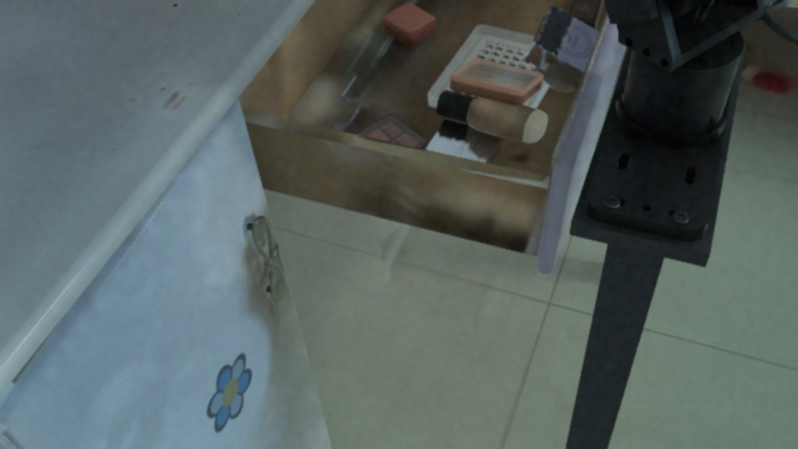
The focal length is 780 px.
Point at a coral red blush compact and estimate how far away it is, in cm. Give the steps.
Location: (399, 24)
Opposite edges: (389, 34), (428, 12)
Apparent span = √((428 - 389)² + (34 - 12)²) = 45 px
Actual span ≈ 4.9 cm
Distance from the camera = focal length · actual span / apparent span = 780 · 4.9 / 45 = 84.9 cm
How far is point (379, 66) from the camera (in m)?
0.840
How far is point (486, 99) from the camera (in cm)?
72.8
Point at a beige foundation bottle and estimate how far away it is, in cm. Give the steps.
Location: (523, 121)
Opposite edges: (467, 112), (546, 128)
Apparent span = √((546 - 467)² + (128 - 112)²) = 81 px
Actual span ≈ 7.3 cm
Distance from the camera = focal length · actual span / apparent span = 780 · 7.3 / 81 = 70.3 cm
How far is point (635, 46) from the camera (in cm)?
45.2
